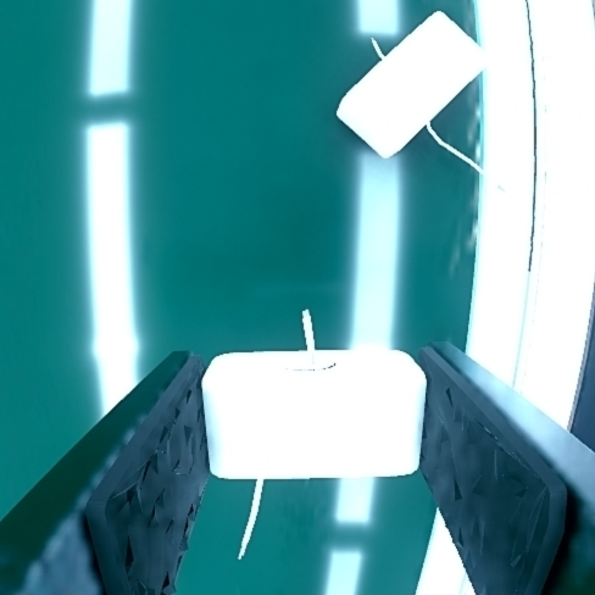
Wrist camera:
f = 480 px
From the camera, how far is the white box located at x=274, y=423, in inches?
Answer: 3.0in.
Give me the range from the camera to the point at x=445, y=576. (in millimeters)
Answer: 150mm.
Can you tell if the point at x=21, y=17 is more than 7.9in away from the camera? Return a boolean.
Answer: False
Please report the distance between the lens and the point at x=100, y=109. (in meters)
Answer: 0.126m.
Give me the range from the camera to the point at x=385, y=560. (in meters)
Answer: 0.151m.
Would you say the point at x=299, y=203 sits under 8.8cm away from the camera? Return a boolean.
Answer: False
